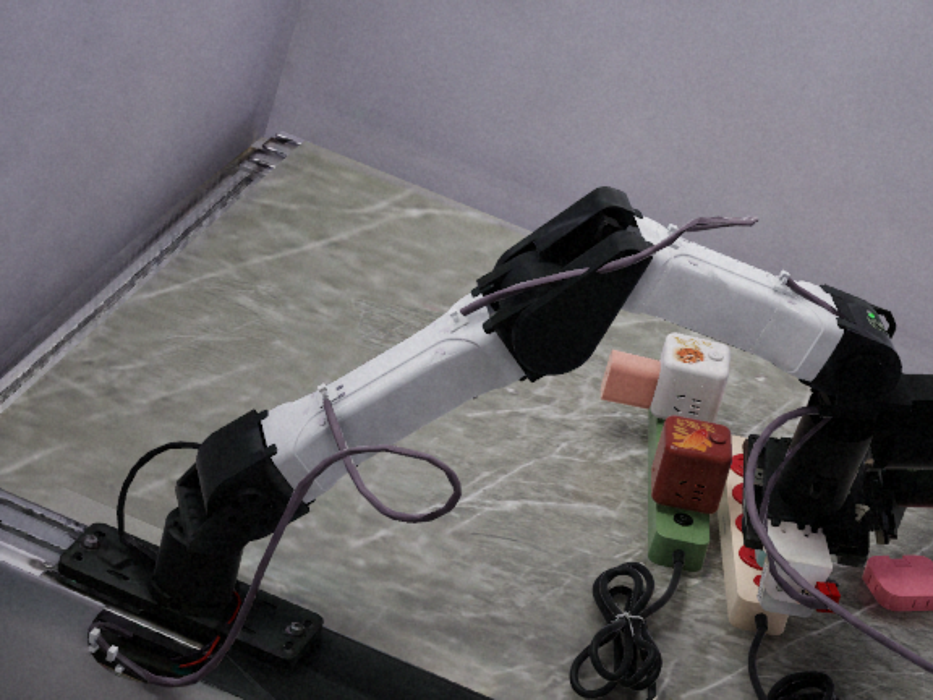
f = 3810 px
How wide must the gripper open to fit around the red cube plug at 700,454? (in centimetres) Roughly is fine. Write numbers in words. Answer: seven centimetres
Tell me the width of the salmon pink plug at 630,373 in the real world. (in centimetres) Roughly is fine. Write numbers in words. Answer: five centimetres
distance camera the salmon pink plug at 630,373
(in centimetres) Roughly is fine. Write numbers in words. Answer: three hundred twenty-five centimetres
